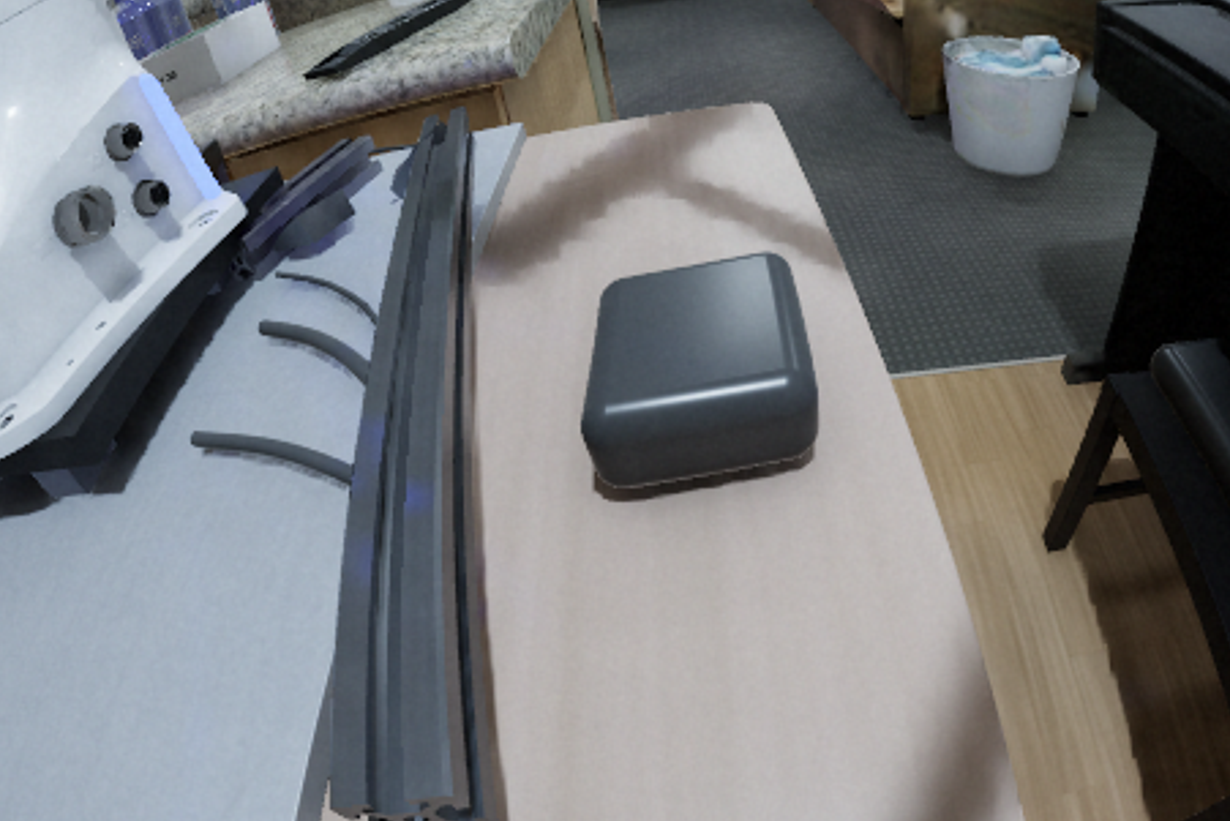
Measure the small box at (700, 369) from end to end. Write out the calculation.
Real size ≈ 5.8 cm
Edge pixels: (586, 390), (809, 349)
Size in the image = √((809 − 586)² + (390 − 349)²) = 227 px
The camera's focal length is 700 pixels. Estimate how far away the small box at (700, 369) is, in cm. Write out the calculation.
Distance from the camera = focal length × real size / size in the image = 700 × 5.8 / 227 = 17.9 cm
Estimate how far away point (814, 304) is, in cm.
24.0
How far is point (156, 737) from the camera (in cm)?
13.4
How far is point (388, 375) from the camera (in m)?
0.189
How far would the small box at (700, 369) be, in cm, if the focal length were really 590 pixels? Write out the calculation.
Distance from the camera = focal length × real size / size in the image = 590 × 5.8 / 227 = 15.1 cm
